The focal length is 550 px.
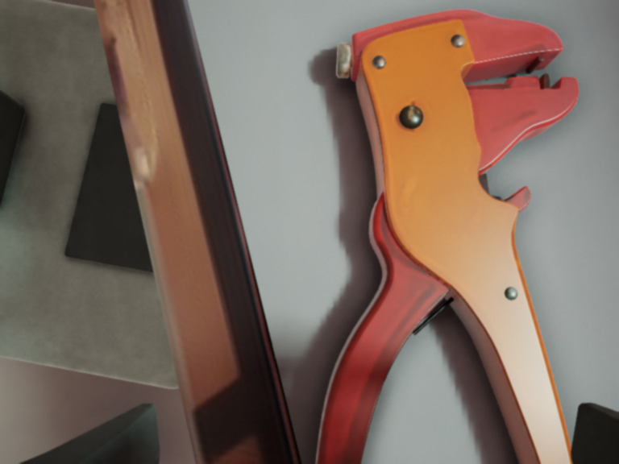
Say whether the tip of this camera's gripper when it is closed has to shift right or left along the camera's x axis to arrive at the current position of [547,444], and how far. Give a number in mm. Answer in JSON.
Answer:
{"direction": "right", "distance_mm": 56}

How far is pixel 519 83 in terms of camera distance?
0.578 ft

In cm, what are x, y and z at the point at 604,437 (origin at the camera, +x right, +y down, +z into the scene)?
(5.7, 4.0, 10.6)

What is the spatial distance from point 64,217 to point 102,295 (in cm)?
11.0

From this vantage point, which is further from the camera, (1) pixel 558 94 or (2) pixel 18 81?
(2) pixel 18 81

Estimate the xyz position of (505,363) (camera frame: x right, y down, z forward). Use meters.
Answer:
(0.057, 0.038, 0.160)

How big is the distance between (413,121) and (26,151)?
0.656 metres

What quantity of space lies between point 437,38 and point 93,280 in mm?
595

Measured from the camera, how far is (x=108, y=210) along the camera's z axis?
675 mm

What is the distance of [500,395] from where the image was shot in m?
0.172

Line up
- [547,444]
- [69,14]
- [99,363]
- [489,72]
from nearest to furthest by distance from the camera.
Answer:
[547,444]
[489,72]
[99,363]
[69,14]

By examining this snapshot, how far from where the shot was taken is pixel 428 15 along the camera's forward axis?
177 mm

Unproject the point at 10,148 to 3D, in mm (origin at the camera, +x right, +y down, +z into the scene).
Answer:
(-367, -103, 678)

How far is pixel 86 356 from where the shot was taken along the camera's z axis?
661 millimetres

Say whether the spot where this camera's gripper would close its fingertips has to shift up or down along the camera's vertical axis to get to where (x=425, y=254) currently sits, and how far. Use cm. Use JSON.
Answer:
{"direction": "up", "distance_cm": 3.6}

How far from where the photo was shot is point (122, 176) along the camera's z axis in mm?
681

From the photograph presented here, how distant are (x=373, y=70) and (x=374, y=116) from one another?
1.4 centimetres

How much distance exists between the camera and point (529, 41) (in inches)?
6.92

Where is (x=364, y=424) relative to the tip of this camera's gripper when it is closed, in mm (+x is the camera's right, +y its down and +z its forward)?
(4, 14, 41)

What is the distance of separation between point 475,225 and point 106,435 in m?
0.117

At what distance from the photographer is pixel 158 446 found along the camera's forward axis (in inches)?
4.66

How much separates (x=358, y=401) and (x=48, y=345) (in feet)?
1.983

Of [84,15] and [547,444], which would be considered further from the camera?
[84,15]

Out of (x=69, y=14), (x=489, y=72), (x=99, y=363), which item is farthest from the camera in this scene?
(x=69, y=14)

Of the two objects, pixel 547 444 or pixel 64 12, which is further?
pixel 64 12

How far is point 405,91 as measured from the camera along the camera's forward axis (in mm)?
171

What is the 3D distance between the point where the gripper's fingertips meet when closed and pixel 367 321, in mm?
48
